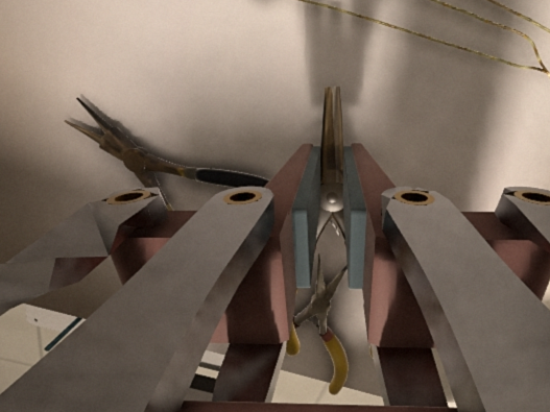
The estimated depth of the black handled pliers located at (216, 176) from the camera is 6 inches.
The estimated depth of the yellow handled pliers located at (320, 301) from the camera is 7 inches.
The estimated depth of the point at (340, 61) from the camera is 5 inches.
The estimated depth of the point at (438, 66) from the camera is 5 inches.
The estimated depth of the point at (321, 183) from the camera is 4 inches.
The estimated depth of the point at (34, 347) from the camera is 61 inches.
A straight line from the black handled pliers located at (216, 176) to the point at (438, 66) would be 5 inches long.
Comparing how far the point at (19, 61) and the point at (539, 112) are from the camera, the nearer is the point at (539, 112).
